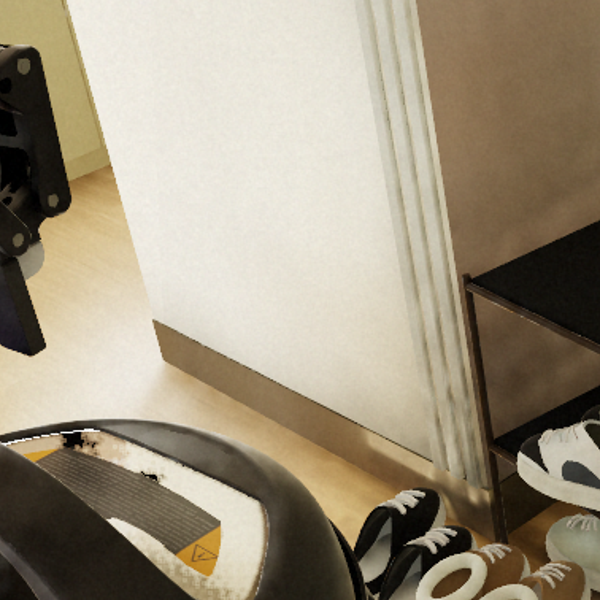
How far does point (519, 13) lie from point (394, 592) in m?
0.85

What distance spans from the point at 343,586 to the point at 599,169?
5.396 feet

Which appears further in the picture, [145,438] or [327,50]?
[327,50]

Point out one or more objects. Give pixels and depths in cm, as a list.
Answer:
- cooker lid (111, 559): 44.4 cm

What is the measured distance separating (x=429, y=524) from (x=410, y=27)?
2.602 feet

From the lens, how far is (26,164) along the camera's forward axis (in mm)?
485

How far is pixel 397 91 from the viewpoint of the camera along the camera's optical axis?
1.85 metres

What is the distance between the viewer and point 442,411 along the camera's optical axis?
82.40 inches

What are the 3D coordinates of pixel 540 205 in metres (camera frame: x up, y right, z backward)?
(0.137, 0.350, -2.005)

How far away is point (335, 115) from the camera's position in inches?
79.27

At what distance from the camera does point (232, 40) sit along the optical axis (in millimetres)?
2156

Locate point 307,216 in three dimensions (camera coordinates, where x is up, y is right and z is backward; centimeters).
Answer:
(13.3, 1.1, -219.6)

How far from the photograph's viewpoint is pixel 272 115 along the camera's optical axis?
84.78 inches

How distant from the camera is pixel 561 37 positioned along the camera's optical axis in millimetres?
1940

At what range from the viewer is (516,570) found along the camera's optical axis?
6.517 feet

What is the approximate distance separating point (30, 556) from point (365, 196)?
162.4 cm

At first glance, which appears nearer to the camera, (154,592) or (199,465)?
(154,592)

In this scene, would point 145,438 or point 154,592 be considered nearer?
point 154,592
